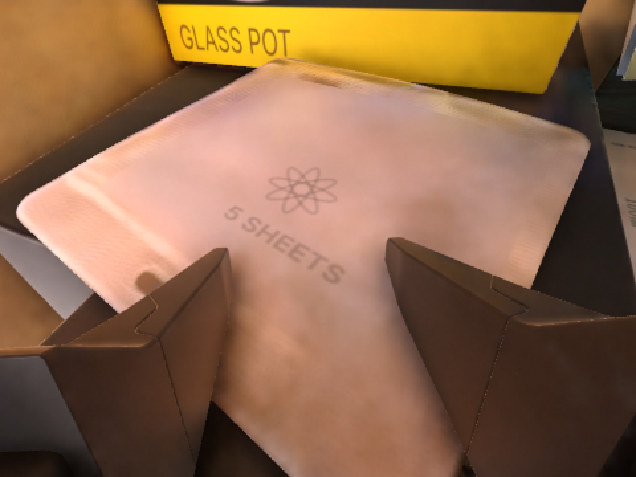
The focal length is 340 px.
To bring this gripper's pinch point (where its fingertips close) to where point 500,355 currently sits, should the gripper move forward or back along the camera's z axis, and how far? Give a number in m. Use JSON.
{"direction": "back", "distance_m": 0.046}

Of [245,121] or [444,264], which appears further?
[245,121]

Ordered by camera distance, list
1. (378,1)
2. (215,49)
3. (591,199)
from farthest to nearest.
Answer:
(215,49)
(378,1)
(591,199)

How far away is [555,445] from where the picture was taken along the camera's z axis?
0.056 metres

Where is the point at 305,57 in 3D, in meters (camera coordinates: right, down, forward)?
(-0.011, -0.129, 0.246)

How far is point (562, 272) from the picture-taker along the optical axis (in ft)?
0.421

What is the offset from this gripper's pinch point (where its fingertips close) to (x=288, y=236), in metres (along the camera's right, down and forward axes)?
(-0.007, -0.007, 0.007)

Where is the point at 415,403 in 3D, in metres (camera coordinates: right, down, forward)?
(0.023, 0.040, 0.088)

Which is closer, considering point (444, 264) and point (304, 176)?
point (444, 264)

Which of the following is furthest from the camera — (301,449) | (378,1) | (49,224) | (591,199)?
(378,1)

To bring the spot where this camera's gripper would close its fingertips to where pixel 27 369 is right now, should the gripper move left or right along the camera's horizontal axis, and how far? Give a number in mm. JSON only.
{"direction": "left", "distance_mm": 26}

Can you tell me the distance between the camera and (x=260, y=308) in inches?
3.99

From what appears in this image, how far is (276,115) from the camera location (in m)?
0.167

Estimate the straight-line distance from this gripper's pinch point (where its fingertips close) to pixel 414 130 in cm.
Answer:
8.8

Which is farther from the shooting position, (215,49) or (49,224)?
(215,49)

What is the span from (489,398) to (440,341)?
0.053ft

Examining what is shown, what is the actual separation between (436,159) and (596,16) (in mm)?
257

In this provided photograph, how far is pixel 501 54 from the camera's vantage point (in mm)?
209

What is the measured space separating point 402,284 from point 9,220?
185 mm

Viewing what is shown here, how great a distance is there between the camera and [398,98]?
0.180 meters

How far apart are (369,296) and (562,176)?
0.346ft

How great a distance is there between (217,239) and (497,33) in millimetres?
194

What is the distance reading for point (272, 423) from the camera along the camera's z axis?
3.22 inches

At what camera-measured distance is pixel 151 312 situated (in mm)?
64

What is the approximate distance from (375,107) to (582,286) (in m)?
0.110

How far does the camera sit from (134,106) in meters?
0.238

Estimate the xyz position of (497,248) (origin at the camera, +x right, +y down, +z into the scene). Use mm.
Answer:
(59, 3, 124)
